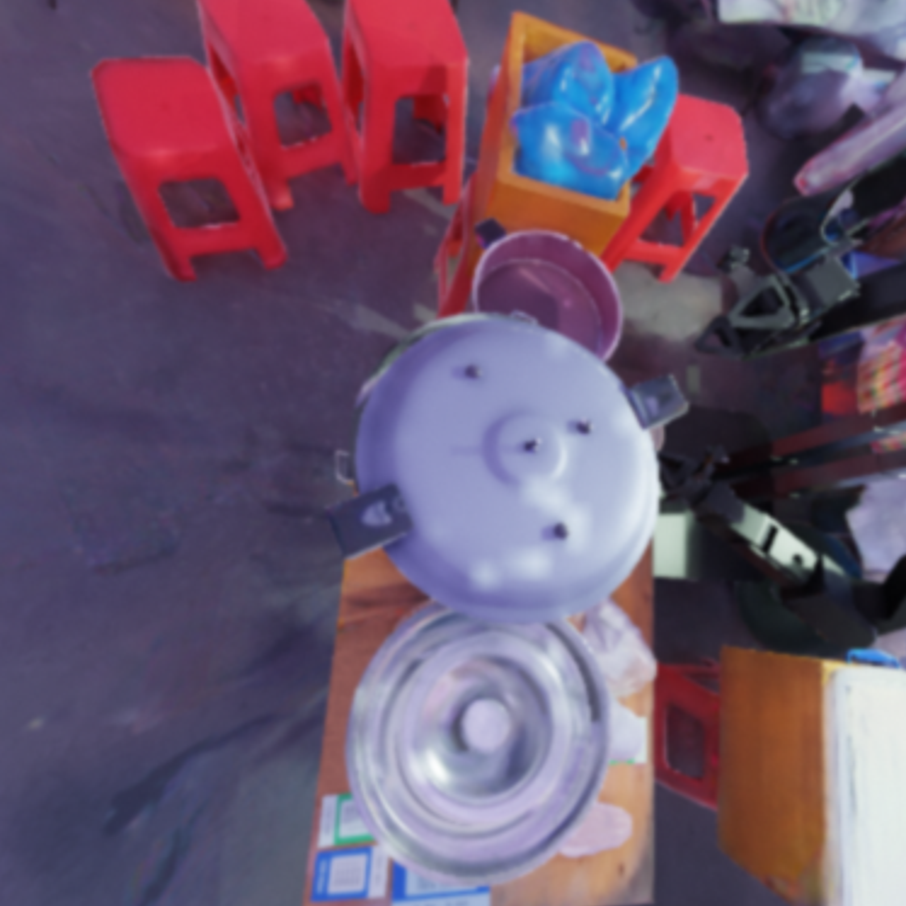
Width across the grey pot lid at (473, 497), please. Tell me briefly.
=> It measures about 350mm.
Can the hand, opened 570mm, get around the red stool at (141, 122)?
=> Yes
Looking at this photo, what's the depth of the orange-brown cooler box at (766, 793)? Tell me briefly.
=> I'd estimate 1045mm.
Of the grey pot lid at (473, 497) and the red stool at (141, 122), which lies nearer to the camera? Tell me briefly.
=> the grey pot lid
At what distance from the camera does the metal container lid at (449, 698) appear? Tell me briefly.
=> Depth: 559mm.
how far the metal container lid at (449, 698) from the grey pot lid at (473, 497)
Tell me briefly.
=> My estimate is 268mm.
